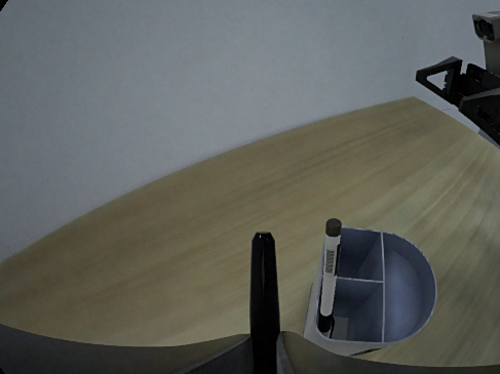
The approach-axis offset between the TCP and the white pen at x=325, y=328 is 3.9 inches.
To center on the white pen at x=325, y=328, the arm must translate right.
